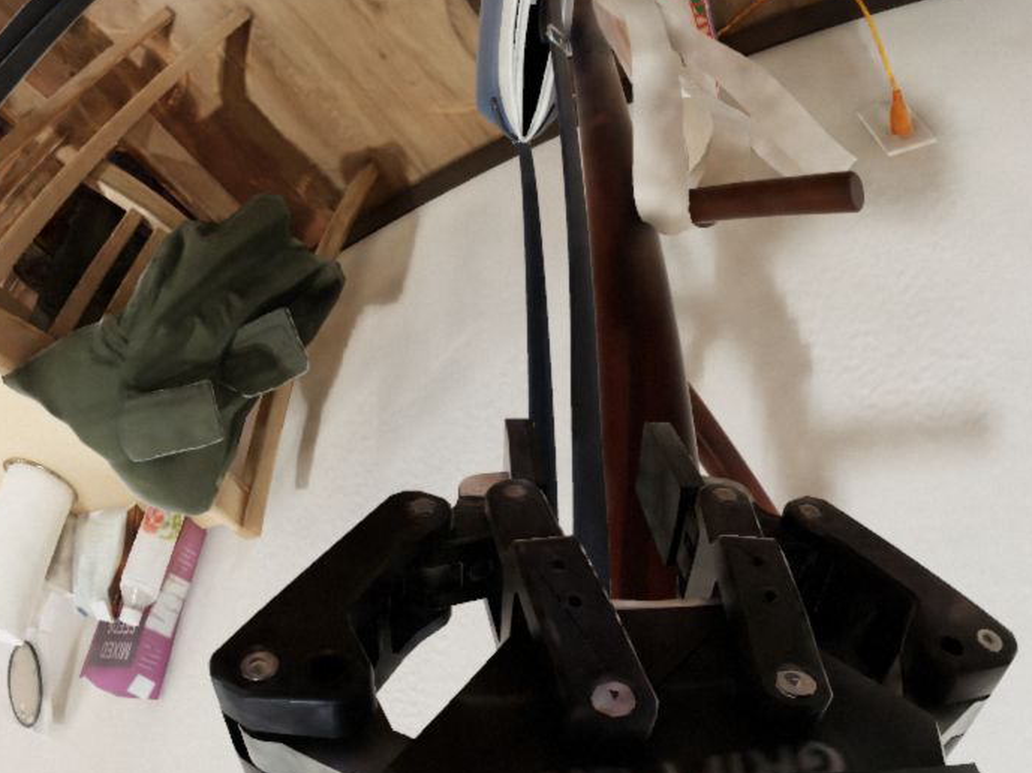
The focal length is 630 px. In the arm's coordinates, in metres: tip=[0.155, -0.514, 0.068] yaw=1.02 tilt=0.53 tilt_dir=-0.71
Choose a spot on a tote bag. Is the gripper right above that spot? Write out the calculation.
Tote bag: pixel (629, 11)
Spot straight below the gripper: (579, 182)
Offset right in the image ≈ 0.035 m
Offset up in the image ≈ 0.026 m
Image right, in the arm's axes = (cos(yaw), sin(yaw)) = (cos(1.02), sin(1.02)) = (0.523, 0.852)
Image up, in the arm's axes = (-sin(yaw), cos(yaw)) = (-0.852, 0.523)
Move = offset right × image right + offset up × image up = 0.035 × (0.523, 0.852) + 0.026 × (-0.852, 0.523) = (-0.004, 0.043) m
Goal = tip + move = (0.155, -0.514) + (-0.004, 0.043) = (0.151, -0.471) m
Distance to move = √((-0.004)² + 0.043²) = 0.043 m
Lined up (within 0.02 m)? 0.043 ≥ 0.02, so no
